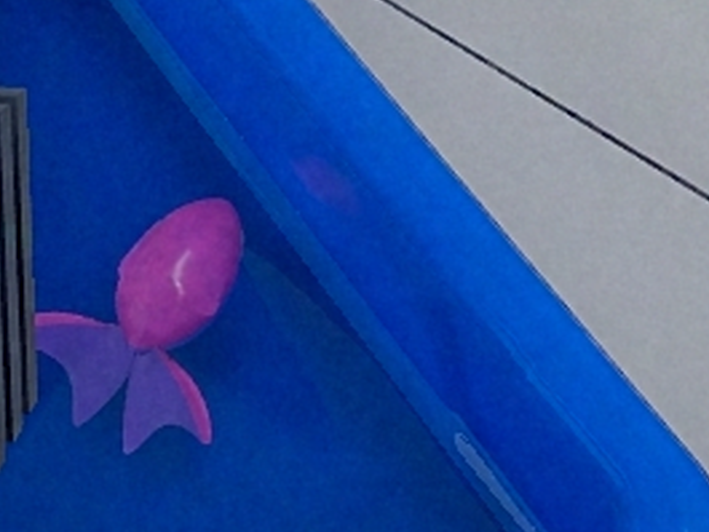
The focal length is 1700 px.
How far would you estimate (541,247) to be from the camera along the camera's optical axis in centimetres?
28.4

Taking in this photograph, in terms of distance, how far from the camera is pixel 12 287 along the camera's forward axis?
94 millimetres

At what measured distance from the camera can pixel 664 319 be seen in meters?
0.275

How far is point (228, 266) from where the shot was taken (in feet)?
0.825

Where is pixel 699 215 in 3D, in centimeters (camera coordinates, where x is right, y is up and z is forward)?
(5.8, 0.9, 28.2)

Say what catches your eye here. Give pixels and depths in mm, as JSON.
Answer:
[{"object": "pink toy fish", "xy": [201, 266], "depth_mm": 249}]

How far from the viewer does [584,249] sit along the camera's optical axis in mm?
283

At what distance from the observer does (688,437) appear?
0.266 meters

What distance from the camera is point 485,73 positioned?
300 millimetres

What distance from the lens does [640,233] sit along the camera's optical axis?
0.282 m
